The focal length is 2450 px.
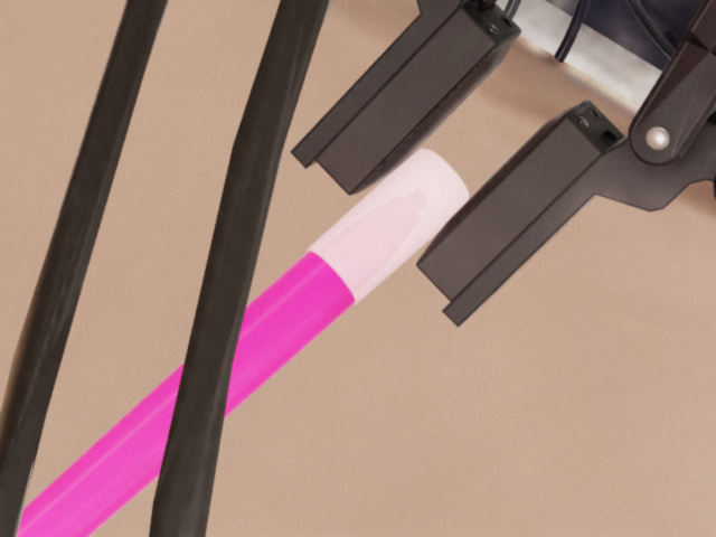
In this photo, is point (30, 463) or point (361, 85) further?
point (361, 85)

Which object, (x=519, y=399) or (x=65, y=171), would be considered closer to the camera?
(x=65, y=171)

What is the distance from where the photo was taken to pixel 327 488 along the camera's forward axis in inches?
31.43

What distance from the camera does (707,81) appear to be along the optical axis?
46.9cm

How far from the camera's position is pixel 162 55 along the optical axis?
2.908 feet

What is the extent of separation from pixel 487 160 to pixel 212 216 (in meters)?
0.16

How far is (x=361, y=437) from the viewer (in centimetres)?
82.3

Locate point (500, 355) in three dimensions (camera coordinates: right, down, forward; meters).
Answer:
(0.052, 0.032, 0.897)

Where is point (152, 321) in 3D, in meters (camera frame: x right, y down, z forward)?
(-0.067, 0.017, 0.797)

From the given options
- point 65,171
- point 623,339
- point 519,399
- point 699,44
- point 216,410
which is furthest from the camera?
point 623,339

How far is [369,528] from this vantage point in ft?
2.62

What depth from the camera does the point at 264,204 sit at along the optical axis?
8.83 inches

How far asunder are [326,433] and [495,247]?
326 millimetres

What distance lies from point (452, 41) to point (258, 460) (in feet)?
1.05

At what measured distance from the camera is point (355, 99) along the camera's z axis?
19.63 inches

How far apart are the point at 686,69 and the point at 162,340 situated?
13.95 inches

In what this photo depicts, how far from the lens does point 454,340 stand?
886mm

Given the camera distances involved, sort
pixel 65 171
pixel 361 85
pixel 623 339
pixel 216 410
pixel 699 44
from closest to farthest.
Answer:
1. pixel 216 410
2. pixel 699 44
3. pixel 361 85
4. pixel 65 171
5. pixel 623 339

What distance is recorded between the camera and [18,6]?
85.5cm

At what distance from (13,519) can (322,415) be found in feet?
1.97

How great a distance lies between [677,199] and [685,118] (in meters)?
0.57

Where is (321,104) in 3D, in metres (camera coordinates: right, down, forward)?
(-0.014, -0.062, 0.926)

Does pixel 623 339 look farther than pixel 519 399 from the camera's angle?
Yes
